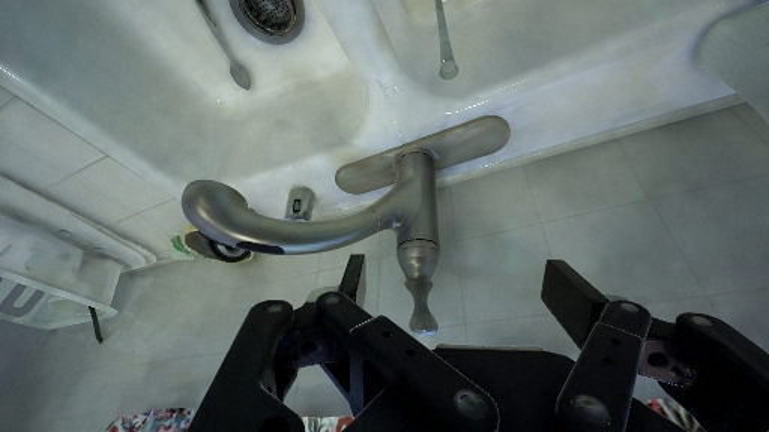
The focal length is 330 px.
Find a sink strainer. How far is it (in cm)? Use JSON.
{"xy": [286, 21], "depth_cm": 54.0}
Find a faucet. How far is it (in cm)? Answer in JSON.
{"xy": [226, 216], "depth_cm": 28.6}
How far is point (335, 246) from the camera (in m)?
0.334
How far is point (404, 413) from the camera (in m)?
0.074
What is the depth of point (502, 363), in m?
0.089
